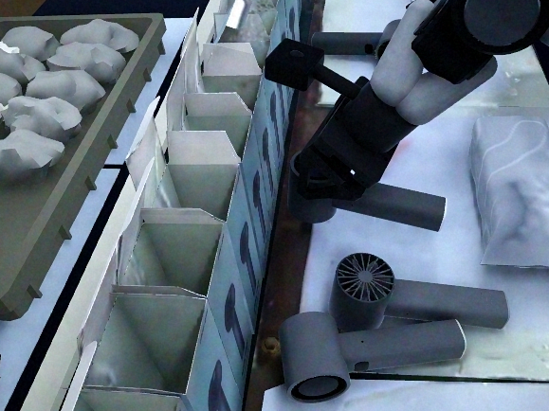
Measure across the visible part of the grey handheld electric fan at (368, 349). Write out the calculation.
Physical size ≈ 16.5 cm
Edges: (281, 361), (465, 336)
Size in the image = √((465 - 281)² + (361 - 336)²) = 186 px
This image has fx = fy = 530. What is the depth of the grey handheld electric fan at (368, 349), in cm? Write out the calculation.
Distance from the camera = focal length · physical size / size in the image = 530 · 16.5 / 186 = 47.0 cm
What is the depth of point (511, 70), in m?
0.801
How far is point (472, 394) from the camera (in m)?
0.469
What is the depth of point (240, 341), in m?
0.487
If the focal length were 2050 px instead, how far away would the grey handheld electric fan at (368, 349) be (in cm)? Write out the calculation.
Distance from the camera = focal length · physical size / size in the image = 2050 · 16.5 / 186 = 181.9 cm
